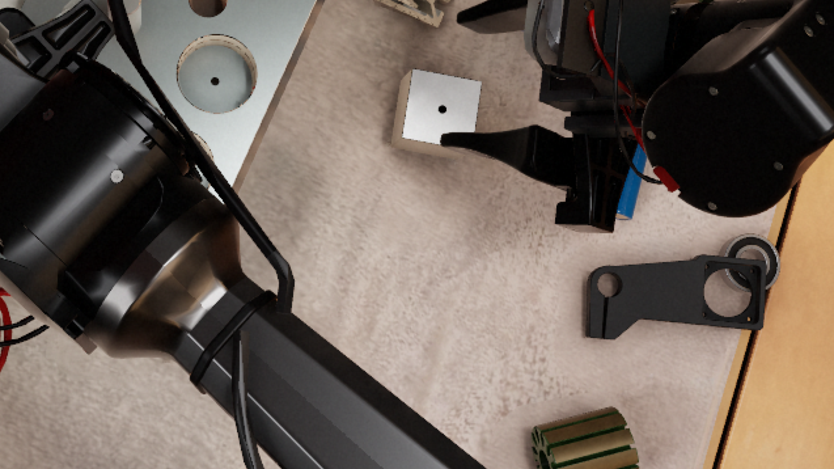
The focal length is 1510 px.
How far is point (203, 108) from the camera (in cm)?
77.0
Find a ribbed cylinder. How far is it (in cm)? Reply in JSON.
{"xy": [570, 443], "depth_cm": 76.1}
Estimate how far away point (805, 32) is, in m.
0.560
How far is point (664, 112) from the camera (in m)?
0.583
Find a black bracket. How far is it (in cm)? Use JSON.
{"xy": [657, 301], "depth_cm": 80.0}
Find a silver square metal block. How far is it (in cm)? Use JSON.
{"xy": [456, 104], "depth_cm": 79.4}
